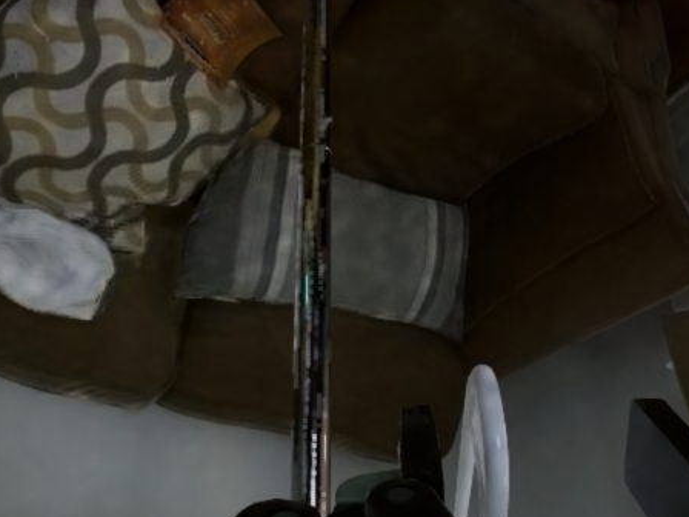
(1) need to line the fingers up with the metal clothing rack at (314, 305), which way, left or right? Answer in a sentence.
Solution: Relative to the gripper, the metal clothing rack at (314, 305) is on the left.
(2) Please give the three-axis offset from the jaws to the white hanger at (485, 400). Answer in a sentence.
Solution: The displacement from the fingertips to the white hanger at (485, 400) in the end-effector frame is 0.3 inches left, 0.0 inches up and 0.8 inches forward.
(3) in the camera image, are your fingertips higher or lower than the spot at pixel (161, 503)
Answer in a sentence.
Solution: In the camera image, the fingertips appear higher than the spot at pixel (161, 503).
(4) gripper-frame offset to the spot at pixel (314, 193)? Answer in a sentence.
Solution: Your fingertips get to the spot at pixel (314, 193) if you move the hand 3.2 inches left, 0.2 inches up and 15.9 inches forward.
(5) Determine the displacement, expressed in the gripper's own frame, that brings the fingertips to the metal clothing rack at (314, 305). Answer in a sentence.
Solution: It's 3.1 inches left, 2.4 inches down and 13.1 inches forward in the gripper's frame.
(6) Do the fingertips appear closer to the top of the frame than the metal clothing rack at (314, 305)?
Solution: No.
